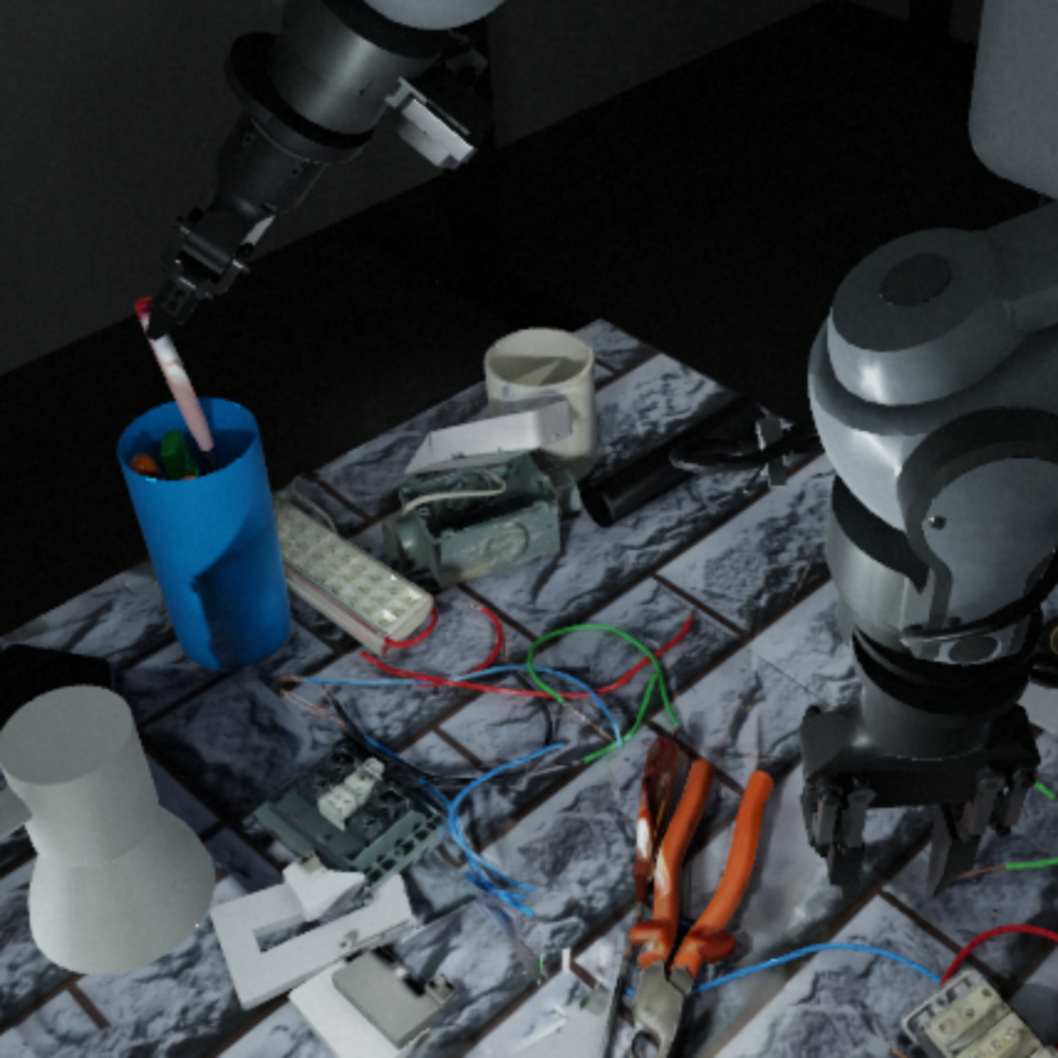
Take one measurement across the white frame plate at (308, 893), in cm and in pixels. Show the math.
Actual span: about 10.1 cm
Opposite edges: (224, 956), (396, 874)
Apparent span = sqrt((396 - 224)^2 + (956 - 874)^2) = 191 px
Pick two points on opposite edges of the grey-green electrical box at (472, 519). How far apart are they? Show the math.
Actual span: about 14.0 cm
Opposite edges: (386, 548), (577, 486)
Apparent span = sqrt((577 - 386)^2 + (548 - 486)^2) = 201 px
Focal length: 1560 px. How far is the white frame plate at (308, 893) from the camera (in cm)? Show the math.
Depth = focal length * actual span / apparent span = 1560 * 10.1 / 191 = 82.5 cm
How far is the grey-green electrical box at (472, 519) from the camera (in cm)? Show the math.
Depth = focal length * actual span / apparent span = 1560 * 14.0 / 201 = 108.7 cm
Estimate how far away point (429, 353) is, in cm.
261.3
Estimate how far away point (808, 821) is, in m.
0.644
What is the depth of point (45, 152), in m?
2.457
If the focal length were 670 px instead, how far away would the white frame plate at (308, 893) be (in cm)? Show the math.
Depth = focal length * actual span / apparent span = 670 * 10.1 / 191 = 35.4 cm
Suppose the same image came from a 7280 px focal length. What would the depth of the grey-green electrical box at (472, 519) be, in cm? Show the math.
Depth = focal length * actual span / apparent span = 7280 * 14.0 / 201 = 507.1 cm
